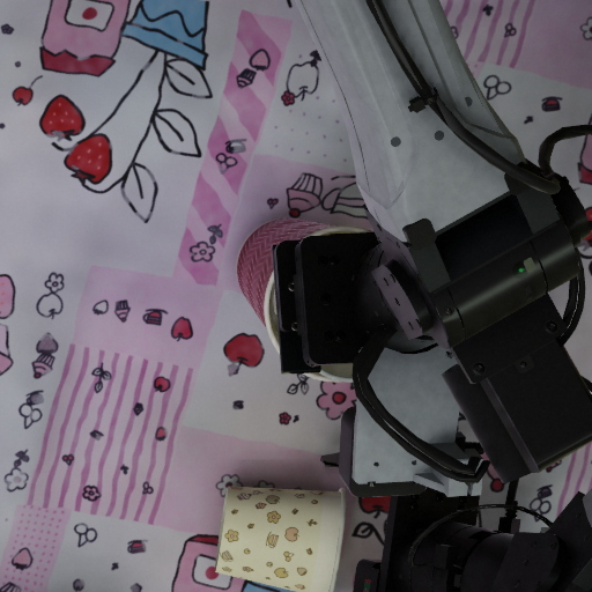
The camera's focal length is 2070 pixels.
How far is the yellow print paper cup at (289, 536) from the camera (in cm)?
123.5
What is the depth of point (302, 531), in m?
1.245
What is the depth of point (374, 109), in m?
0.828
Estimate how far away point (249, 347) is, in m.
1.287
